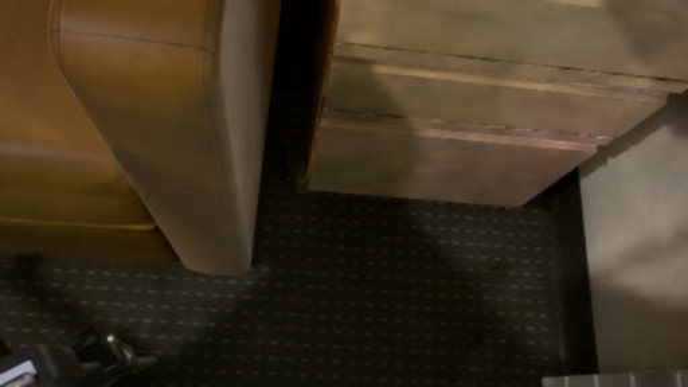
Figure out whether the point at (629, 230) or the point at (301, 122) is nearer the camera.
point at (629, 230)
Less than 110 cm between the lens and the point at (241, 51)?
Yes.
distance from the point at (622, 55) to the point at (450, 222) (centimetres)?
55.1
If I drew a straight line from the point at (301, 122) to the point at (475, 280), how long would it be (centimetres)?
44.5
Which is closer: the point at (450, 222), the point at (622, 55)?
point at (622, 55)
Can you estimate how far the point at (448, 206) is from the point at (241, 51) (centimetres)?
66.6
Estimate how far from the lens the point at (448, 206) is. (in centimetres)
106.7
